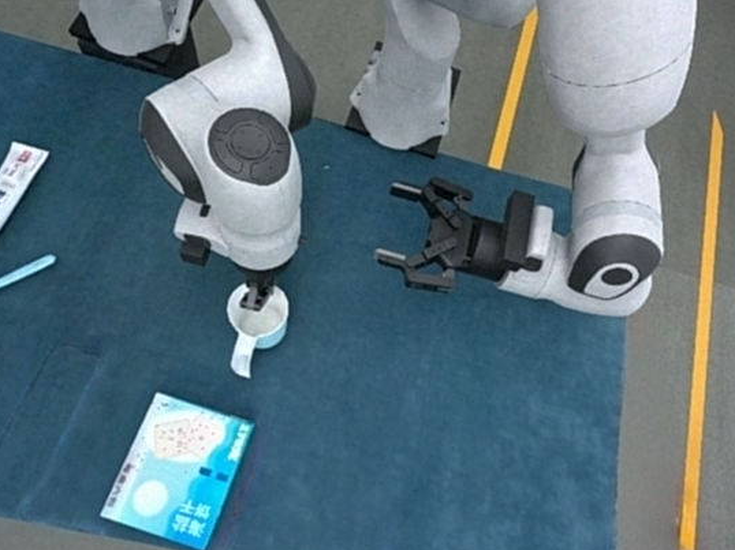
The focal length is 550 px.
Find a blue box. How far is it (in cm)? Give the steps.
Position in the image: (190, 438)
Endpoints: (129, 450), (229, 489)
Size in the image = √((229 - 129)² + (489 - 450)²) = 107 px
Physical size ≈ 13.8 cm
Depth = focal length × physical size / size in the image = 550 × 13.8 / 107 = 70.9 cm
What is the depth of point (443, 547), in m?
0.783
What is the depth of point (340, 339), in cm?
85.7
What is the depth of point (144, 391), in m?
0.787
